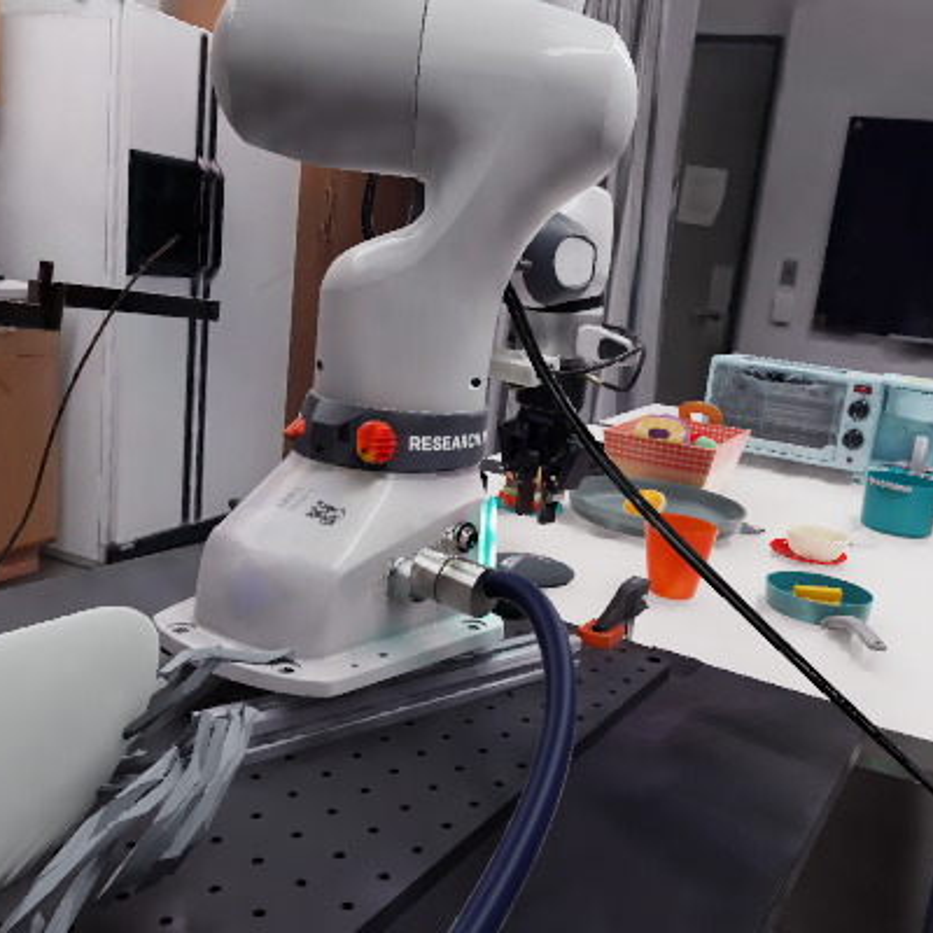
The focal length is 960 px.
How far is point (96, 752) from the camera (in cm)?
42.0
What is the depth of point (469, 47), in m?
0.537
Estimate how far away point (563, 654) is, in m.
0.468
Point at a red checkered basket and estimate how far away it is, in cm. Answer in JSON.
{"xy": [675, 453], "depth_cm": 146.0}
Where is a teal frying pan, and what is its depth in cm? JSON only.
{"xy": [857, 621], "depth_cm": 94.8}
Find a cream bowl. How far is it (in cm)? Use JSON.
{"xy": [796, 535], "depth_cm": 123.1}
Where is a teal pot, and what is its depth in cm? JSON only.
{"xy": [913, 514], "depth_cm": 142.8}
